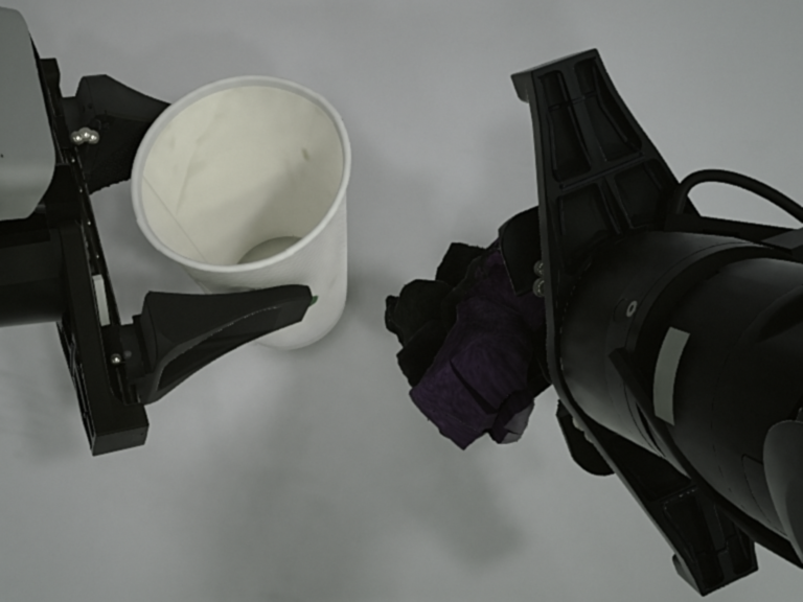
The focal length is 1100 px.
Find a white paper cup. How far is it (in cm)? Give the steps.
Pixel: (210, 157)
Edges: (133, 207), (345, 214)
Apparent size = √((345 − 133)² + (214 − 207)²) = 212 px
True size ≈ 7.9 cm
Depth = focal length × true size / apparent size = 1100 × 7.9 / 212 = 41.0 cm
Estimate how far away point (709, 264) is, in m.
0.26
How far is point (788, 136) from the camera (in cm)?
53.7
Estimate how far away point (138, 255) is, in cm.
53.0
